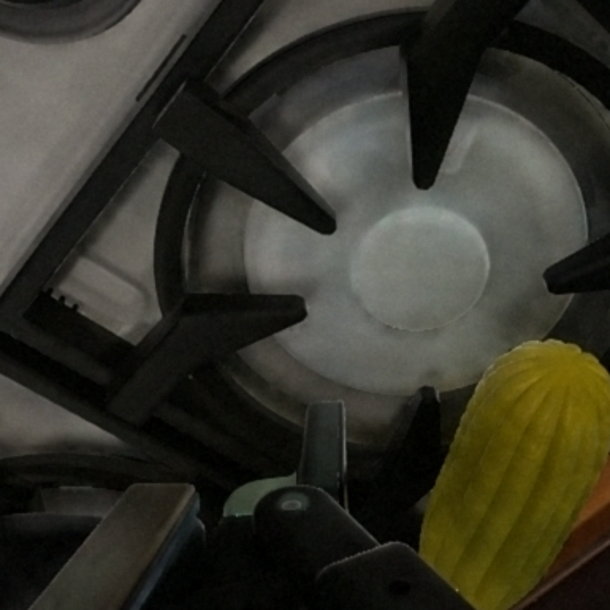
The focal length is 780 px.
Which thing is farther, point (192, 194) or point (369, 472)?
point (369, 472)

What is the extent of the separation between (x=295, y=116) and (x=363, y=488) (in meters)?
0.094

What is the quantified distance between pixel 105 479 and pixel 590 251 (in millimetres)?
129

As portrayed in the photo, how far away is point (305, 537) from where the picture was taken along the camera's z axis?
10.6 centimetres

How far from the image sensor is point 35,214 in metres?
0.176

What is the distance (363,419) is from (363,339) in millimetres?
30

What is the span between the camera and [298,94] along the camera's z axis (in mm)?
159

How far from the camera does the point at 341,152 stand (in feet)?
0.529

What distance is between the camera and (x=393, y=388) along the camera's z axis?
19.6 centimetres

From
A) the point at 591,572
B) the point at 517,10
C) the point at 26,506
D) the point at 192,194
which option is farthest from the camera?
the point at 591,572

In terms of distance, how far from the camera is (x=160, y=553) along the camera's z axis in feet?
0.332

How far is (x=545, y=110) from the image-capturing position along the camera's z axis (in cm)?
16.0

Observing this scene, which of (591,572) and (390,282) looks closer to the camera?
(390,282)

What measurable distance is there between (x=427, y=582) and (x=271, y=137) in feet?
0.340

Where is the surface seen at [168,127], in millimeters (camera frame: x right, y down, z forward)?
(-25, -32, 143)

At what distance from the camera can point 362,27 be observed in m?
0.141

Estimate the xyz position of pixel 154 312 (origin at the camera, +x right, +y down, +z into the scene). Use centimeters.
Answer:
(-3.5, 0.2, 18.9)
